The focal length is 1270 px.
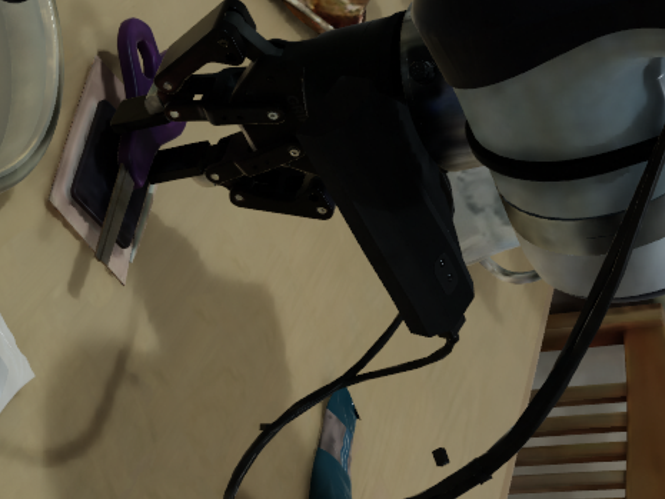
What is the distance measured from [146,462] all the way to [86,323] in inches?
3.31

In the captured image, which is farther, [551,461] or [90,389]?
[551,461]

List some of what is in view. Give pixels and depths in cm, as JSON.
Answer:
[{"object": "purple scissors", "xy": [135, 142], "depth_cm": 69.6}, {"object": "chair", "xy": [647, 436], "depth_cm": 151.0}]

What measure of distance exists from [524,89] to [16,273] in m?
0.29

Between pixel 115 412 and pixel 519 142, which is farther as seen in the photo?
pixel 115 412

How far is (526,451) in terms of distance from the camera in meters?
1.55

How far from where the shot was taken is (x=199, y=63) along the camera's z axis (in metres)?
0.64

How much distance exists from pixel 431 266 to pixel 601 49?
0.599ft

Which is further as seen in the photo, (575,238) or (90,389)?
(90,389)

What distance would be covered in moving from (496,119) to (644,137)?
53 mm

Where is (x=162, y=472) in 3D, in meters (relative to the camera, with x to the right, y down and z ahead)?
(-0.094, 0.123, 0.700)

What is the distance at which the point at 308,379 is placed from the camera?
35.10 inches

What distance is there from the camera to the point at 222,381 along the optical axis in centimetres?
78.4

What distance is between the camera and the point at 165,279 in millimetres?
752

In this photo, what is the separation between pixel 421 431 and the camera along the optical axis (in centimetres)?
105.8

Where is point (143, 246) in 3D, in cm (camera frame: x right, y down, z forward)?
(-11.0, -0.2, 73.9)

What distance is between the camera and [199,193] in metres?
0.81

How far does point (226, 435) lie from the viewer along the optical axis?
2.535 ft
